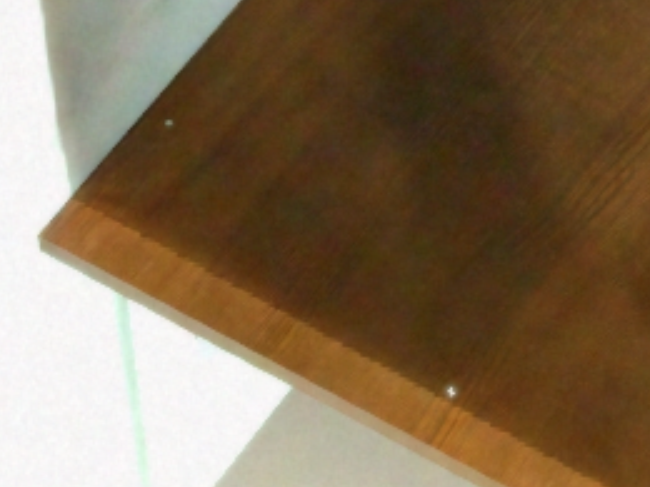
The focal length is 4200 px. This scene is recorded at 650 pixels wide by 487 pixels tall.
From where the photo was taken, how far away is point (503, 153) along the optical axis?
12.826 feet

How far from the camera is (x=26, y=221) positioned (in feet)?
12.596

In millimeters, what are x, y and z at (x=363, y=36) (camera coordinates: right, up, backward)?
(37, 197, -3992)

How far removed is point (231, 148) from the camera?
3923 mm

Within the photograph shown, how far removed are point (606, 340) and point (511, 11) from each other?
38.5 cm

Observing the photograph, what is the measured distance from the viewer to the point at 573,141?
154.13 inches

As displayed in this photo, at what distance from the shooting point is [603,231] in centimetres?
385.6

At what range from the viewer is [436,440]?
373.5 centimetres

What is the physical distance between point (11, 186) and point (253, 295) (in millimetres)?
244

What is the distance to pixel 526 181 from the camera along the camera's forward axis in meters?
3.891

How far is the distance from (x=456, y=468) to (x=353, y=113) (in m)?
0.393

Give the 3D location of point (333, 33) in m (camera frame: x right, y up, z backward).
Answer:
(0.008, 0.200, -3.995)

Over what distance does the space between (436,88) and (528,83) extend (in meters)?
0.087

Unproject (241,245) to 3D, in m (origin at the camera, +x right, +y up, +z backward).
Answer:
(-0.077, -0.002, -3.861)

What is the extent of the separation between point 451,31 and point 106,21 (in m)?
0.379

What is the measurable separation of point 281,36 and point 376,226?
239 millimetres

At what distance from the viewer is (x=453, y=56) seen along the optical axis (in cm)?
397.5

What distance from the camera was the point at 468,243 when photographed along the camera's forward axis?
385.3 cm
